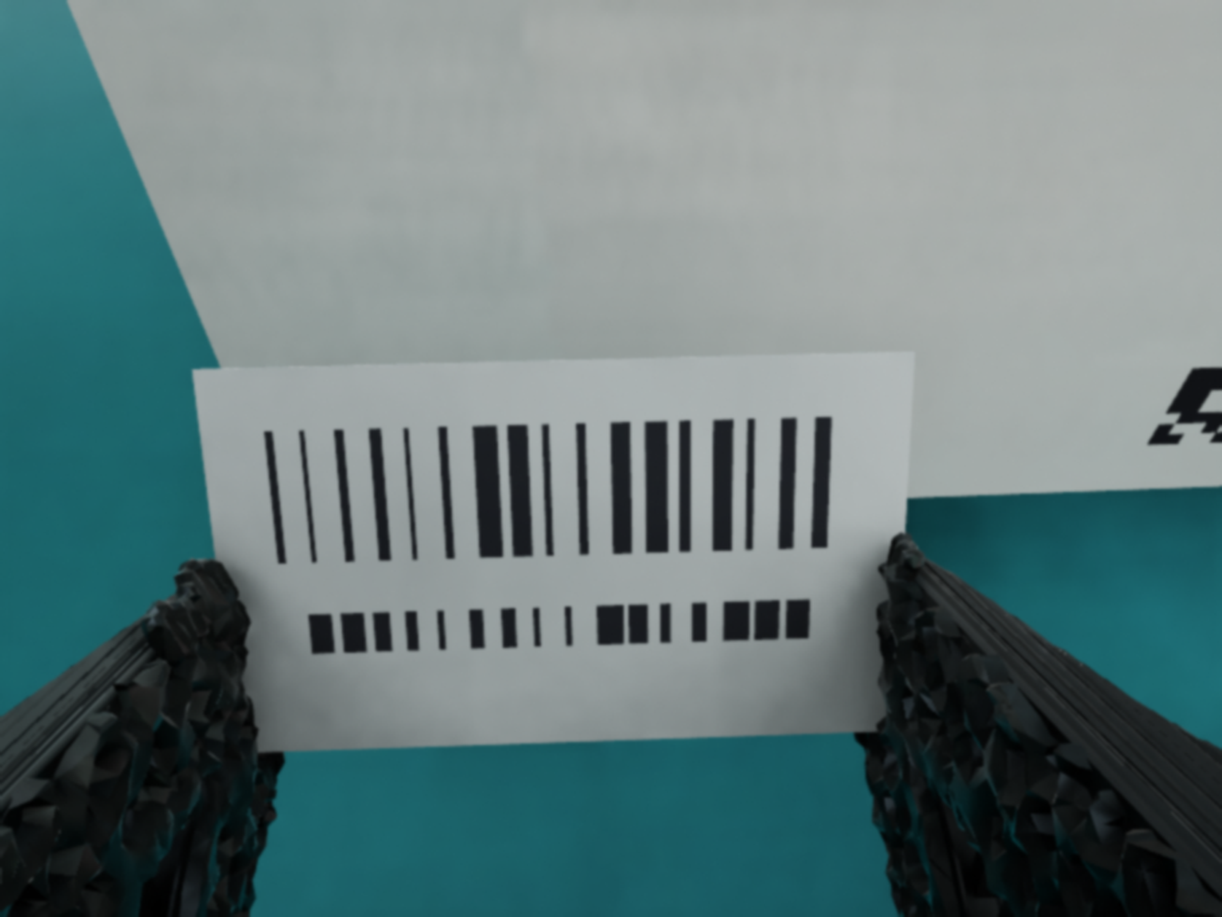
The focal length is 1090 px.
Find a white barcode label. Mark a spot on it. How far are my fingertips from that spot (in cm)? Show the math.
Where the fingertips would meet: pixel (566, 606), depth ≈ 9.9 cm
White barcode label: pixel (591, 548), depth ≈ 8.8 cm
Ahead = object depth - fingertip depth = 8.8 - 9.9 = -1.1 cm
Right of the fingertips ≈ 0.2 cm
Down from the fingertips ≈ -0.6 cm
Distance = sqrt(ahead^2 + right^2 + down^2) = sqrt((-1.1)^2 + 0.2^2 + (-0.6)^2) = 1.3 cm
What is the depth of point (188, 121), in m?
0.12
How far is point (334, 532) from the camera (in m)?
0.09
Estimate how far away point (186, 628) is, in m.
0.08
